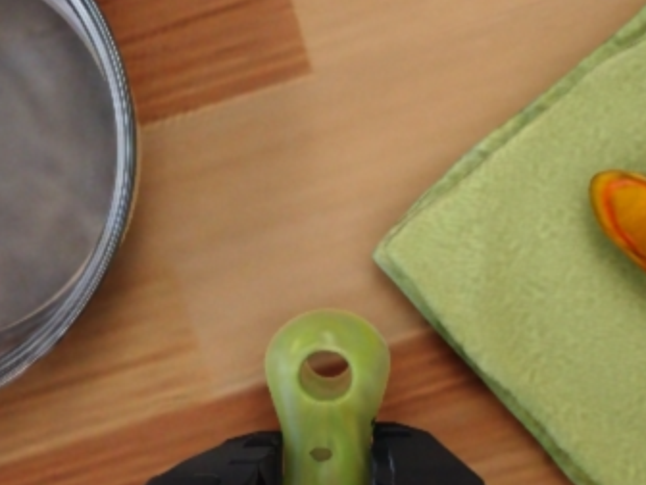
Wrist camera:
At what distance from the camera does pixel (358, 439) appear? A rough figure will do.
16 cm from the camera.

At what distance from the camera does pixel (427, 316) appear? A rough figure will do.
18 cm from the camera.

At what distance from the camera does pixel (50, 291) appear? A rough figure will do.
19 cm from the camera.

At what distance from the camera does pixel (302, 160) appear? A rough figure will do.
19 cm from the camera.

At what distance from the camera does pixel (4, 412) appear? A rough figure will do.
19 cm from the camera.

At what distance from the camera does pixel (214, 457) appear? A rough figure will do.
15 cm from the camera.

